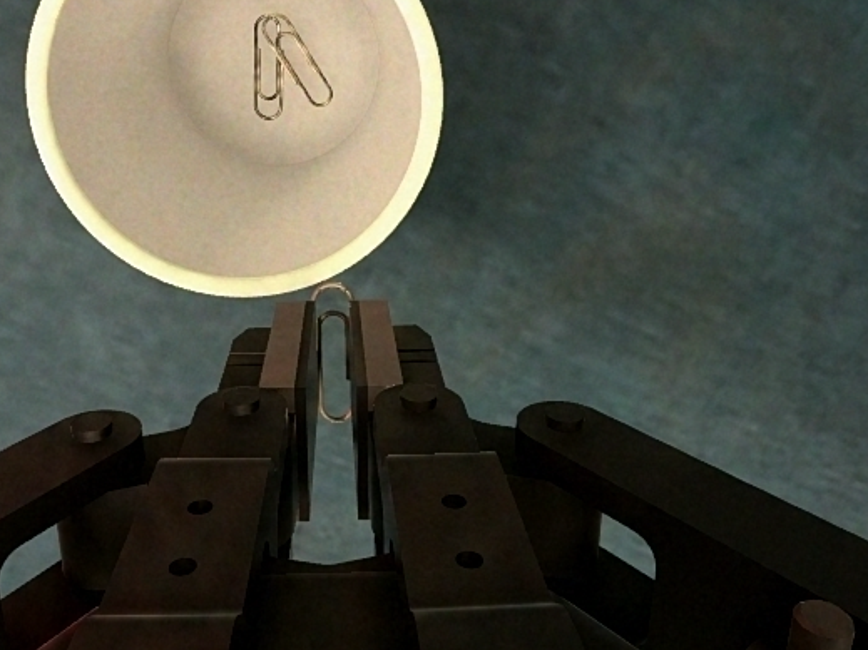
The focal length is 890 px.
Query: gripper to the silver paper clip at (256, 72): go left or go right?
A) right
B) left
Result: B
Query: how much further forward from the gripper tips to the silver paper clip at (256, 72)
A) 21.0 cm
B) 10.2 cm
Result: B
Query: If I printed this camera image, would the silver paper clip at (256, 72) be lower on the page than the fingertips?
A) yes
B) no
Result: B
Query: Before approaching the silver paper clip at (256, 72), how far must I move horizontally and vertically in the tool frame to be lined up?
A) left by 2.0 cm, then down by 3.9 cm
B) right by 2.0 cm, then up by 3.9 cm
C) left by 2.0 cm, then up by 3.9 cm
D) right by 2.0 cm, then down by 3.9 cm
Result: C
